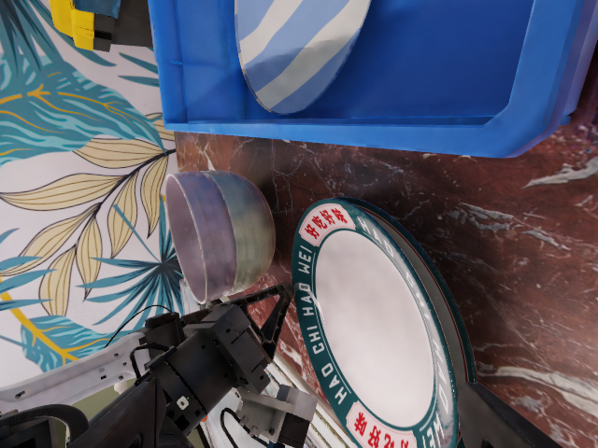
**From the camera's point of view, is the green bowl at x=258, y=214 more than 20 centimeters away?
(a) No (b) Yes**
b

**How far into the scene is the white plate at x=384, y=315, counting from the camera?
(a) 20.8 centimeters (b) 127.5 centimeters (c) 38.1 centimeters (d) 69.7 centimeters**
a

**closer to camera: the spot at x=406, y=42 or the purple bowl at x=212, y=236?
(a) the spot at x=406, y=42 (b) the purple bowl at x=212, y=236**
a

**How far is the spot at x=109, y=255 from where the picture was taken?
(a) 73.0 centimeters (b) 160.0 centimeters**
a

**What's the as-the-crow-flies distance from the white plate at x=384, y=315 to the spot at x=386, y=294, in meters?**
0.017 meters

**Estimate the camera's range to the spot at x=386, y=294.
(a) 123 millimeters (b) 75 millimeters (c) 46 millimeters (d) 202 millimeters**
d

